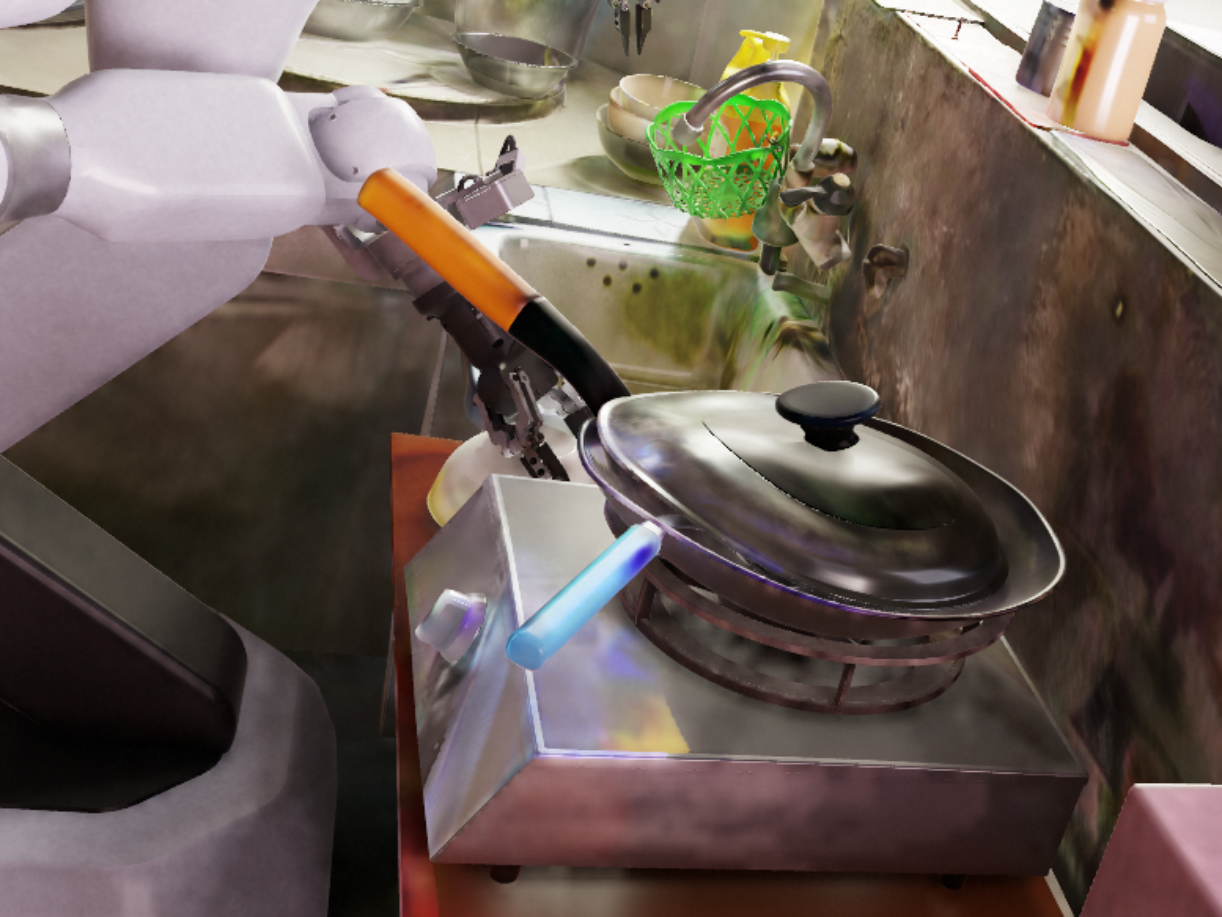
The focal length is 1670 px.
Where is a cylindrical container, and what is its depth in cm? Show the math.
Location: (1107, 76)
Edge pixels: (1064, 51), (1148, 77)
Apparent size = √((1148 - 1064)² + (77 - 51)²) = 88 px
Physical size ≈ 6.8 cm
Distance from the camera = focal length · physical size / apparent size = 1670 · 6.8 / 88 = 129.0 cm
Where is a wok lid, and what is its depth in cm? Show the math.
Location: (829, 485)
Edge pixels: (672, 391), (1000, 588)
Apparent size = √((1000 - 672)² + (588 - 391)²) = 383 px
Physical size ≈ 24.0 cm
Distance from the camera = focal length · physical size / apparent size = 1670 · 24.0 / 383 = 104.6 cm
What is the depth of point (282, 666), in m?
1.691
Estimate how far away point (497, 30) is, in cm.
236.9
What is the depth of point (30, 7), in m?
0.962
